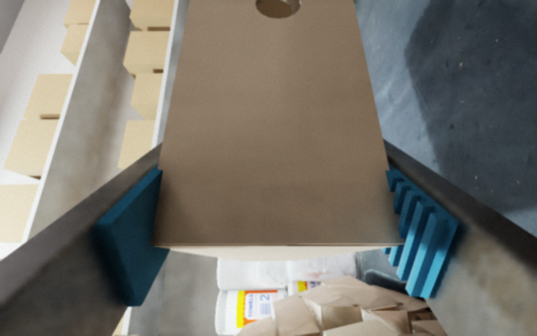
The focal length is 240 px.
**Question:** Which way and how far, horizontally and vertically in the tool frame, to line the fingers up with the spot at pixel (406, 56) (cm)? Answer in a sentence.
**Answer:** The alignment correction needed for the spot at pixel (406, 56) in the gripper's own frame is 23.6 cm right and 4.0 cm up.

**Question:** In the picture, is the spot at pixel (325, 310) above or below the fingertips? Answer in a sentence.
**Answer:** In the picture, the spot at pixel (325, 310) is below the fingertips.

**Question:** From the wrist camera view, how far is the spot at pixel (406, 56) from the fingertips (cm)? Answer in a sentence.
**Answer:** Measured at the fingertips, my distance to the spot at pixel (406, 56) is 43.7 cm.

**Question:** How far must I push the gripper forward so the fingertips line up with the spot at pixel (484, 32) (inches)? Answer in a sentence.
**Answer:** The forward offset of the spot at pixel (484, 32) from the gripper's fingertips along the gripper's pointing direction is 8.6 in.

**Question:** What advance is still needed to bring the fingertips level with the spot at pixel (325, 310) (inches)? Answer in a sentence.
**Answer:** The forward offset of the spot at pixel (325, 310) from the gripper's fingertips along the gripper's pointing direction is 5.5 in.

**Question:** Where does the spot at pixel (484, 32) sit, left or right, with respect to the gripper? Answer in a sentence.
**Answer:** The lateral correction needed for the spot at pixel (484, 32) is to the right.

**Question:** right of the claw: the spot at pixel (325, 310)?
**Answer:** yes

